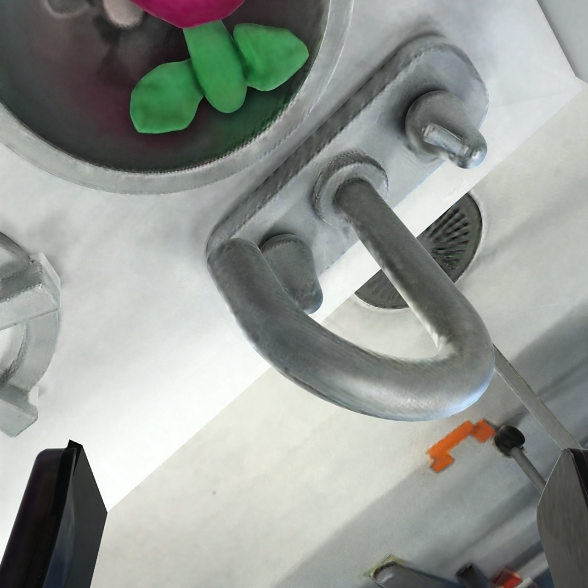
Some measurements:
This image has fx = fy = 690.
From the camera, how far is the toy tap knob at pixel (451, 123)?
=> 29.5 cm
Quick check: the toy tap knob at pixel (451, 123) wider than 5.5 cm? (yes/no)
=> no
